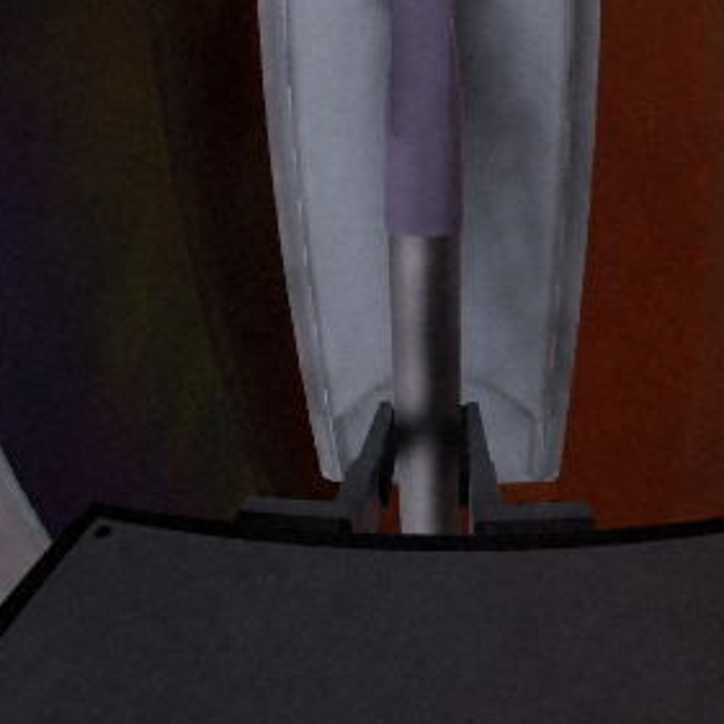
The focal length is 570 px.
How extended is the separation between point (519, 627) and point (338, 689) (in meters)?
0.031

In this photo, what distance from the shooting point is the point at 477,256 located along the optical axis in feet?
0.643

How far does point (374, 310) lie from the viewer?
0.215m

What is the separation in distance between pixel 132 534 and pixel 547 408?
177 mm

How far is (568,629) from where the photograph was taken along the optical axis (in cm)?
8.5

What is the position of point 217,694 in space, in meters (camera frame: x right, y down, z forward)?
(-0.024, 0.052, 0.078)

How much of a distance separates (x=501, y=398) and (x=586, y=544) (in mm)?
135

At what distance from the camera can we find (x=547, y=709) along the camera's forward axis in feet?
0.231

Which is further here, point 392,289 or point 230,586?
point 392,289

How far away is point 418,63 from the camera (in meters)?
0.138

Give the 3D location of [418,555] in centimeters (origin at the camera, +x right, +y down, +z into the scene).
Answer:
(1.0, 3.8, 10.7)

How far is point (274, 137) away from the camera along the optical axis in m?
0.189

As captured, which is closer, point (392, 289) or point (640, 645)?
point (640, 645)

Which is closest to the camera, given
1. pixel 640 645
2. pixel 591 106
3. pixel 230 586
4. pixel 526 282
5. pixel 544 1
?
pixel 640 645

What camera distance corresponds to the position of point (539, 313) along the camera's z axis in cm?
20.6

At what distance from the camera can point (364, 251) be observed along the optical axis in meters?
0.202

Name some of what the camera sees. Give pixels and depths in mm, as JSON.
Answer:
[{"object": "long metal rod", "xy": [413, 96], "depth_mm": 141}]

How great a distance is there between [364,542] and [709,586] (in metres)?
0.067
